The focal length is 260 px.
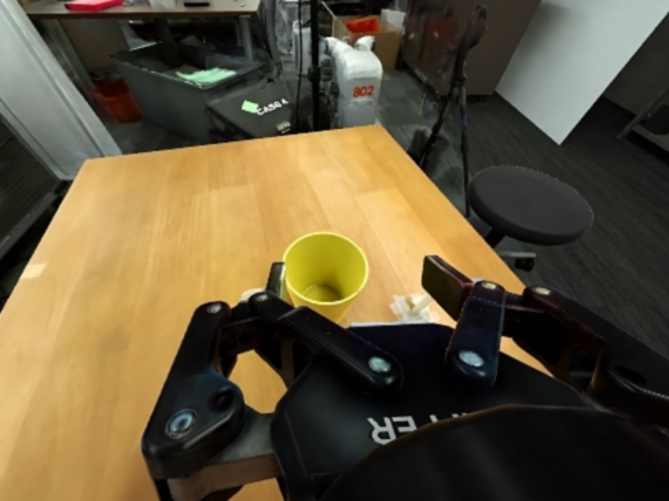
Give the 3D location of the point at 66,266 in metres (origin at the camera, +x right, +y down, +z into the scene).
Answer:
(-0.344, 0.018, 0.289)

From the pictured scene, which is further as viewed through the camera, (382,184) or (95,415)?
(382,184)

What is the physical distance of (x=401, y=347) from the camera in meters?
0.089

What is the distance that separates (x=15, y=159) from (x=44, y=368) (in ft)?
4.579

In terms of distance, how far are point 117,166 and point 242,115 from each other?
1.002 metres

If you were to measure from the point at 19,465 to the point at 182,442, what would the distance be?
28.7 centimetres

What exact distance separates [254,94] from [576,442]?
5.759ft

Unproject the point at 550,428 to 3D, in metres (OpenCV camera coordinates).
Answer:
(0.027, 0.022, 0.038)

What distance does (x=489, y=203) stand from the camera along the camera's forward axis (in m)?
0.858

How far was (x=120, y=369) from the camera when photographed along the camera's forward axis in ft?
0.769

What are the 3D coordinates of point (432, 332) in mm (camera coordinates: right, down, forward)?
(32, 27, 96)

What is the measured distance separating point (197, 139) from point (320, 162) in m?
1.687

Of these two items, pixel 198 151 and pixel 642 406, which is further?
pixel 198 151

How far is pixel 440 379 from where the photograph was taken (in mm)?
78

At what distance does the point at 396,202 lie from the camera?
0.416 m

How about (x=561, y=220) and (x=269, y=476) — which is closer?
(x=269, y=476)

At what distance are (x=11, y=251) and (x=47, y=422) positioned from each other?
162.7 cm

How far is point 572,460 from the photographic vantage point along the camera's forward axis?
0.035 metres

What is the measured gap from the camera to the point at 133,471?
0.646 feet

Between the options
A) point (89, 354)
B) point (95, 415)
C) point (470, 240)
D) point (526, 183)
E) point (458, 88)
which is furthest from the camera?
point (458, 88)

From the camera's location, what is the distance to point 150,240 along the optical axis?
12.82 inches

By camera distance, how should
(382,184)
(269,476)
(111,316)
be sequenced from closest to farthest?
(269,476), (111,316), (382,184)

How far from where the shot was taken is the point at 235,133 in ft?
4.057
